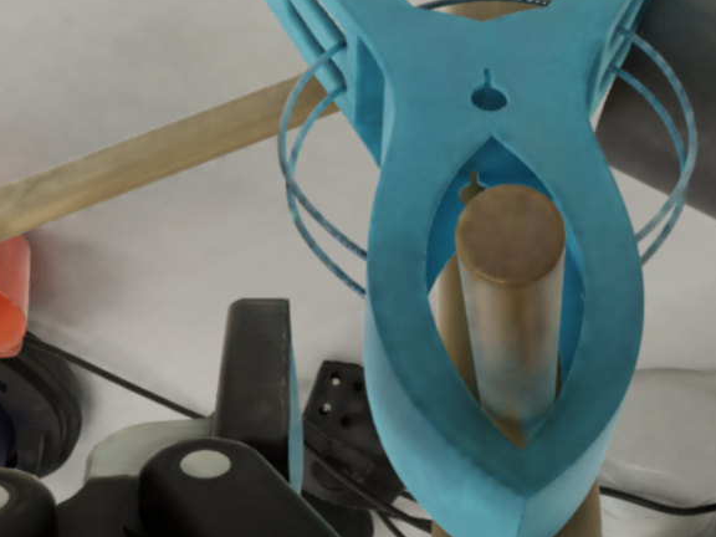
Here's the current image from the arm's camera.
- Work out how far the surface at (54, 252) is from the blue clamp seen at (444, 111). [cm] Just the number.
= 48.5
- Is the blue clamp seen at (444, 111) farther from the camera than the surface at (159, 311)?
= no
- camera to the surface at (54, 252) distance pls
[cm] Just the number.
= 64.9
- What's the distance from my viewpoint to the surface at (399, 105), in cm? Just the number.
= 19.0
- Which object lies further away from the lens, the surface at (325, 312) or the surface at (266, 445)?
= surface at (325, 312)
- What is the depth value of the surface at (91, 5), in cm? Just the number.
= 53.4
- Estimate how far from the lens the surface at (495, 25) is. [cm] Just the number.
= 19.8
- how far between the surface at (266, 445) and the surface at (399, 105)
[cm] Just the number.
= 7.3
